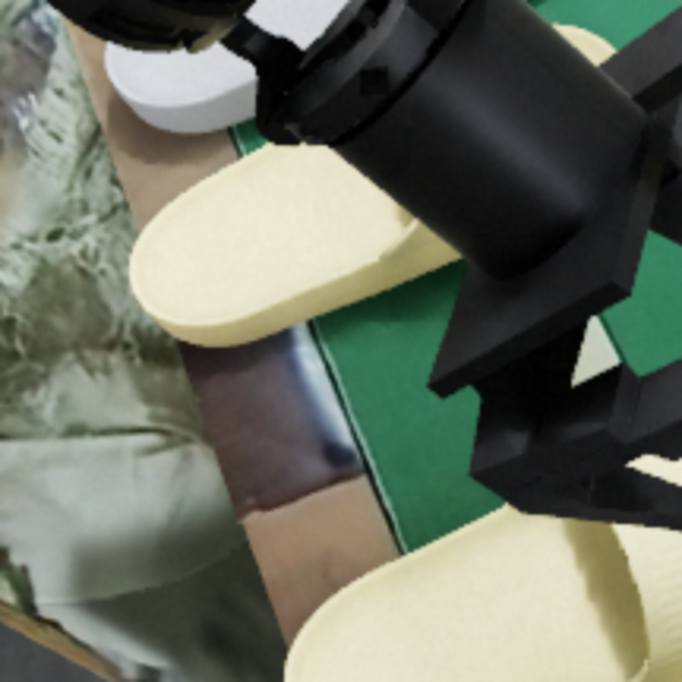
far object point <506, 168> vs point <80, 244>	Point <80, 244>
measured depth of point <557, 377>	374 mm
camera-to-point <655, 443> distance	336 mm
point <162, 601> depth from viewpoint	899 mm
